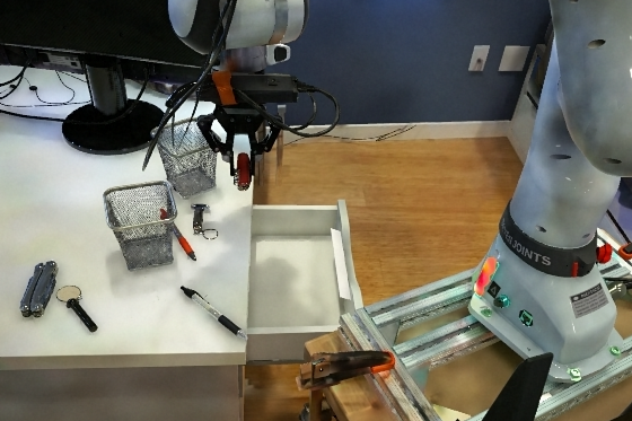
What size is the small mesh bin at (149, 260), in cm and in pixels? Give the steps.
Actual size ≈ 13.5 cm
Edges: (135, 184), (151, 268)
Size in pixels = √((151 - 135)² + (268 - 184)²) = 86 px
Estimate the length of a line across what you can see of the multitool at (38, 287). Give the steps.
Actual size ≈ 4.4 cm
Edges: (26, 283), (53, 292)
Size in pixels = √((53 - 26)² + (292 - 283)²) = 28 px
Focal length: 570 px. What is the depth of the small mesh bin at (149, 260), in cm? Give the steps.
Distance = focal length × actual size / size in pixels = 570 × 13.5 / 86 = 89.5 cm
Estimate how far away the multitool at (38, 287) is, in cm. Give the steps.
Distance = focal length × actual size / size in pixels = 570 × 4.4 / 28 = 89.6 cm
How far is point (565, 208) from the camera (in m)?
0.658
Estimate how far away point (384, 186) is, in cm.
235.1
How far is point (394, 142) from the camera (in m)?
2.602
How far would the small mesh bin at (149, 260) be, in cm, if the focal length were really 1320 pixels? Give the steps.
Distance = focal length × actual size / size in pixels = 1320 × 13.5 / 86 = 207.2 cm
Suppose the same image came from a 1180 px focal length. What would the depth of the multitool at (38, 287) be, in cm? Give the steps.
Distance = focal length × actual size / size in pixels = 1180 × 4.4 / 28 = 185.4 cm
